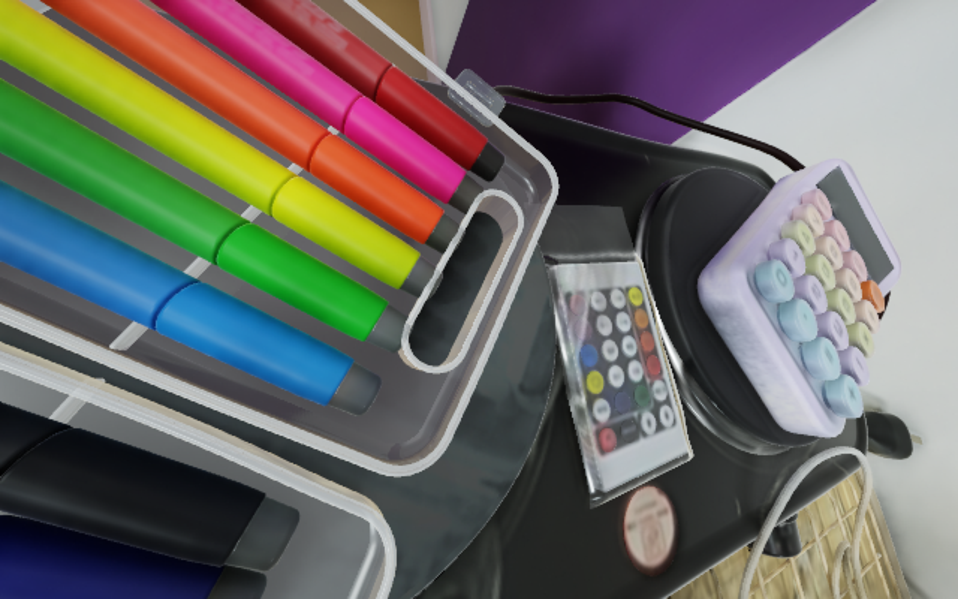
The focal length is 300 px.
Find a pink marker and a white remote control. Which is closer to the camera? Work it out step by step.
Pink marker: at (214, 21), depth: about 7.0 cm
White remote control: at (647, 423), depth: about 11.7 cm
Compare the depths: 7.0 < 11.7
Closer to the camera: pink marker
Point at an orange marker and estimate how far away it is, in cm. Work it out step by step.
Position in the image: (144, 39)
Edge pixels: (175, 87), (202, 45)
Span in the image = sqrt((202 - 175)^2 + (87 - 45)^2) = 50 px
True span: about 1.1 cm
Distance = focal length * true span / span in the image = 300 * 1.1 / 50 = 6.6 cm
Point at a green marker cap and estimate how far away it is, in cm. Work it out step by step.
Position in the image: (374, 318)
Edge pixels: (304, 311), (328, 265)
Span in the image = sqrt((328 - 304)^2 + (311 - 265)^2) = 52 px
True span: about 1.1 cm
Distance = focal length * true span / span in the image = 300 * 1.1 / 52 = 6.3 cm
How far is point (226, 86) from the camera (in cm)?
6.7
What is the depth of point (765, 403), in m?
0.137
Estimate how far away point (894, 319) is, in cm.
26.1
